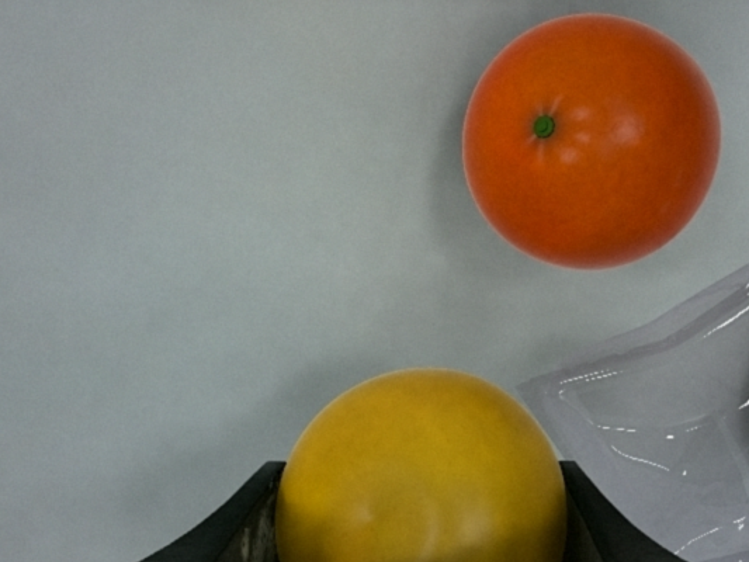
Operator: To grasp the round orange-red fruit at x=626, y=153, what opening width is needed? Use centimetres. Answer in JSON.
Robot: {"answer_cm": 7.1}
